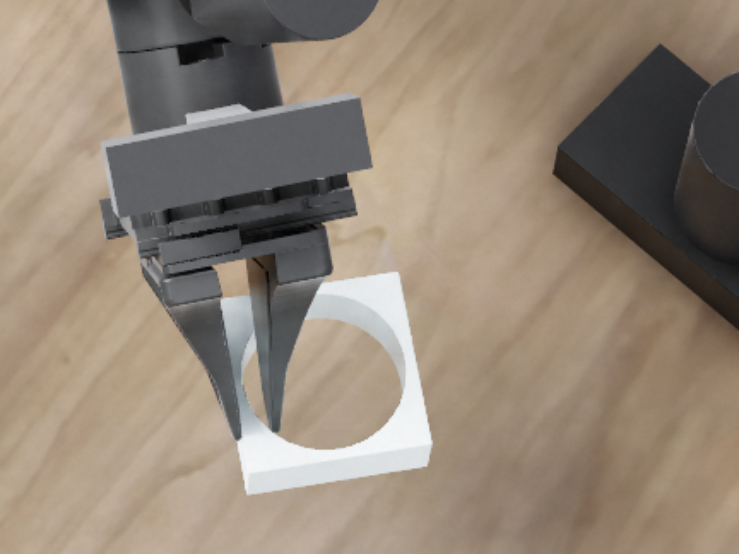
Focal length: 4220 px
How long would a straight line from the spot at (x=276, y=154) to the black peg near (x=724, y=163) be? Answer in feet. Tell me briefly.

0.9 feet

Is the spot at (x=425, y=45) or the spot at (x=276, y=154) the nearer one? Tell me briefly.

the spot at (x=276, y=154)

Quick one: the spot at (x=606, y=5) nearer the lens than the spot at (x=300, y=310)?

no

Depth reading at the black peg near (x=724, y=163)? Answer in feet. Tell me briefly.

Around 5.5 feet.

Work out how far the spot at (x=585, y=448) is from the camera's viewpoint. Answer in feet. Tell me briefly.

Roughly 5.7 feet from the viewpoint.

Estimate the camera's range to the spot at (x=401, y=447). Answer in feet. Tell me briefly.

About 5.3 feet.

